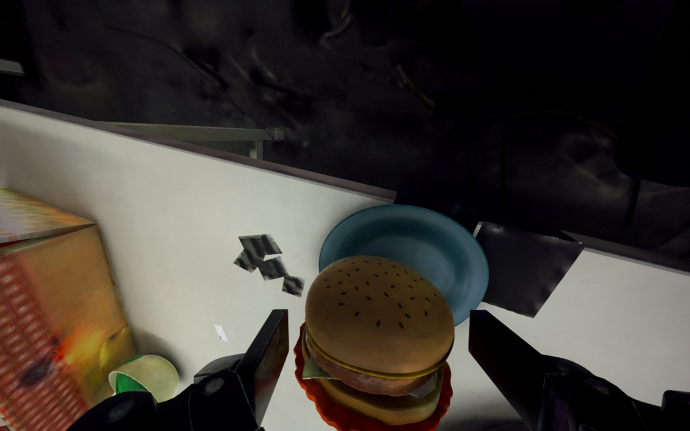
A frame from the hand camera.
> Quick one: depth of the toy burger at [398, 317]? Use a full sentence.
The z-distance from the camera to the toy burger at [398, 317] is 7.9 cm.
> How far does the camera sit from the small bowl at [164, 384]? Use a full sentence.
Judging by eye, the small bowl at [164, 384] is 25.3 cm from the camera.
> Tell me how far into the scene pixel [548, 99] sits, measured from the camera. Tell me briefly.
The z-distance from the camera to pixel [548, 99] is 66.5 cm.
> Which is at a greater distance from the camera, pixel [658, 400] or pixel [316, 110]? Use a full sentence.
Between pixel [316, 110] and pixel [658, 400], the one that lies farther from the camera is pixel [316, 110].
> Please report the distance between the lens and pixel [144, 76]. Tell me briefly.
Pixel [144, 76] lies at roughly 102.8 cm from the camera.
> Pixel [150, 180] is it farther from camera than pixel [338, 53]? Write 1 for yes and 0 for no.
0
